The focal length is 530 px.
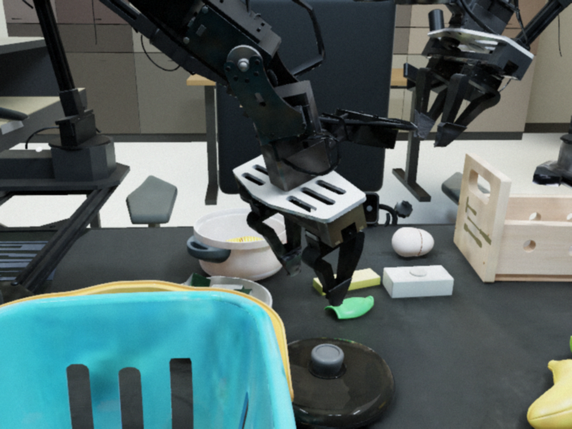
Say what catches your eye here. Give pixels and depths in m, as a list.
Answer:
- toy boiled egg [404,246]: 0.679 m
- wooden container [501,239]: 0.614 m

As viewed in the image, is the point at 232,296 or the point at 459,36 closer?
the point at 232,296

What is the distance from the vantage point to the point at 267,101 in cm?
38.9

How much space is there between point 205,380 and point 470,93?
722mm

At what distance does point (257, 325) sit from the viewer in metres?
0.304

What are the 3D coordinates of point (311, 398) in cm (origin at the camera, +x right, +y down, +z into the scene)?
(2.0, 14.2, 41.2)

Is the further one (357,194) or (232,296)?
(357,194)

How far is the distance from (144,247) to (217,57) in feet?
1.308

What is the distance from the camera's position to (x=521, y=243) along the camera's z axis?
24.24 inches

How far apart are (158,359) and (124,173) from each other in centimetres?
67.6

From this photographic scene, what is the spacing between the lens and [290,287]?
61.7cm

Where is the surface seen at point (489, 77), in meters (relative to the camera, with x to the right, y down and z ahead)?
(0.208, -0.139, 0.544)

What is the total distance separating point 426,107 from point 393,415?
0.349m

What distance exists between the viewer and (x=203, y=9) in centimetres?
36.4

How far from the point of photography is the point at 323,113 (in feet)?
1.532

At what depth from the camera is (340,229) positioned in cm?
40.3

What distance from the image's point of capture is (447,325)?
546 mm

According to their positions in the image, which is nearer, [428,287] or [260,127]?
[260,127]
